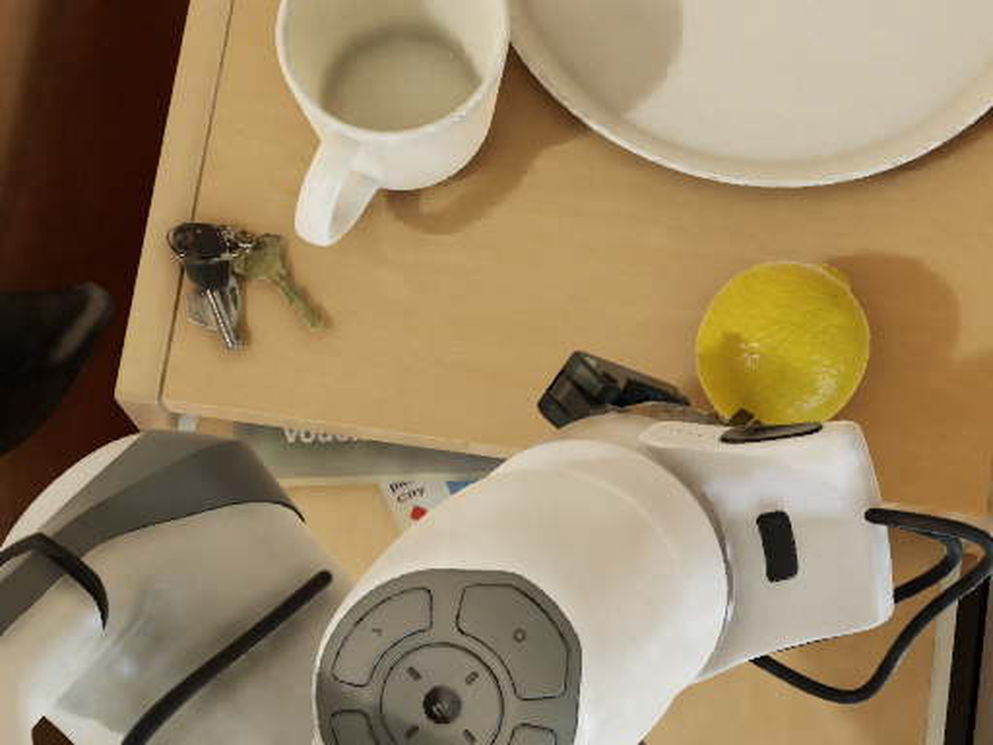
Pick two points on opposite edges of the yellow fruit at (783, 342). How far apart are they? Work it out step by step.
True size ≈ 6.9 cm
Edge pixels: (696, 342), (868, 342)
Size in pixels = 868 - 696 = 172 px
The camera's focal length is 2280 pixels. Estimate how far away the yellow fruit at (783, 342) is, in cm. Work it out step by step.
Distance = focal length · true size / size in pixels = 2280 · 6.9 / 172 = 91.5 cm
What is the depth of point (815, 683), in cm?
76.9
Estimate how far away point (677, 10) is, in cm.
100.3
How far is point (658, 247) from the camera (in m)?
0.988
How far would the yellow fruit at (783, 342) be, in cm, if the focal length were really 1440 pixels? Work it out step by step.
Distance = focal length · true size / size in pixels = 1440 · 6.9 / 172 = 57.8 cm
